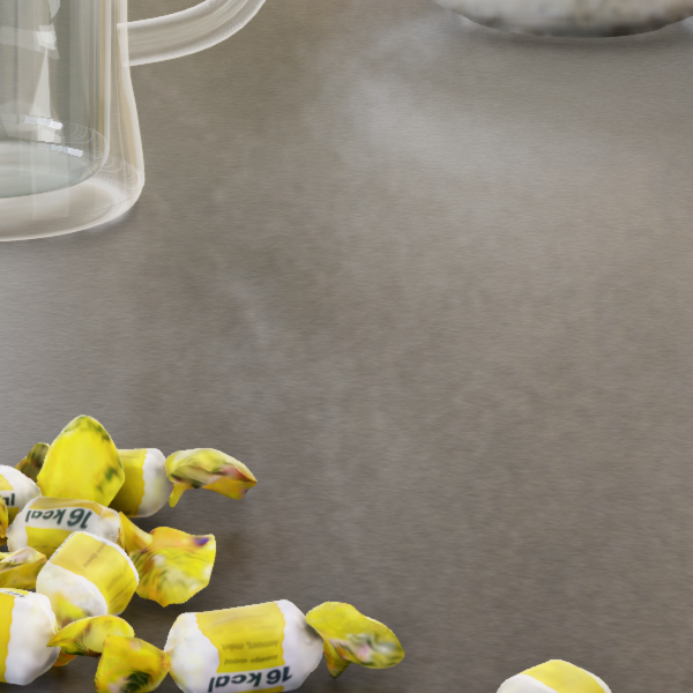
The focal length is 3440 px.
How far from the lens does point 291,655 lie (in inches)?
24.16

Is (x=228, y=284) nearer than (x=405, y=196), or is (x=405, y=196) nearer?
(x=228, y=284)

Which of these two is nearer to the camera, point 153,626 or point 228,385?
point 153,626

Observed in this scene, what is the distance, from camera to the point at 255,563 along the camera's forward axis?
26.79 inches

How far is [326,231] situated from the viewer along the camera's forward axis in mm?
922

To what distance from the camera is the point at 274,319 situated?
0.842m

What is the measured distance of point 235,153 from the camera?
3.294 feet

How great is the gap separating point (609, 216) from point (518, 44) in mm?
226

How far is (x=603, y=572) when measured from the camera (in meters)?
0.680

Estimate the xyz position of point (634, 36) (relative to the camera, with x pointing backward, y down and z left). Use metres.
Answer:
(-1.178, -0.106, -0.099)

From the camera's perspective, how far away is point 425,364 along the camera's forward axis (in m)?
0.810

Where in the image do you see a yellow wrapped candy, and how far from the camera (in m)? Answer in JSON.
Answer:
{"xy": [246, 667], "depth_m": 0.613}

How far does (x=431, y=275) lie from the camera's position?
2.899ft

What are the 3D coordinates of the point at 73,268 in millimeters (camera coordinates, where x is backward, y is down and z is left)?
(-881, -20, 70)

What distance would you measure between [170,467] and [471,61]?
45.9 cm

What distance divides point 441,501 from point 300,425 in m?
0.057

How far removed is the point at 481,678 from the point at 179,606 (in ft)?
0.213

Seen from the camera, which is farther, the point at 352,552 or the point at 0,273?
the point at 0,273
